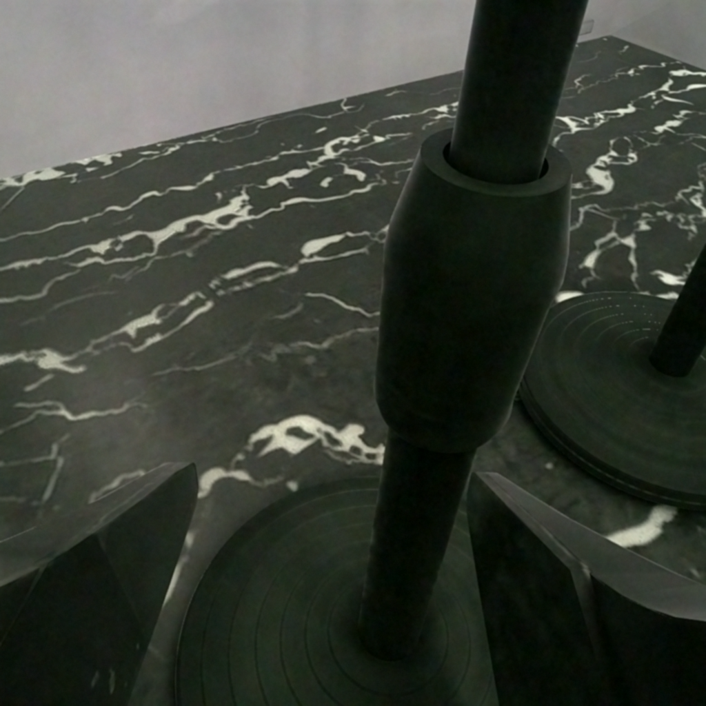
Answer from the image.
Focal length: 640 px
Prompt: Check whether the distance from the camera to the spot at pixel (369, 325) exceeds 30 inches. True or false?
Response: false

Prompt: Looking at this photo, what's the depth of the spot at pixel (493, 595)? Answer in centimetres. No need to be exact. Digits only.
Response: 13

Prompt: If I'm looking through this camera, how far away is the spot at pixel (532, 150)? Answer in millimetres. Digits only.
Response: 73

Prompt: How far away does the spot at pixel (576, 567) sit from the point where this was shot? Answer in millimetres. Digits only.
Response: 89

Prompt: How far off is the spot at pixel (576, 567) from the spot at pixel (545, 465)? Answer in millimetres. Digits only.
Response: 154

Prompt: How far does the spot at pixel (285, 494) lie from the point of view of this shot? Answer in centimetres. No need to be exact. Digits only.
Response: 22

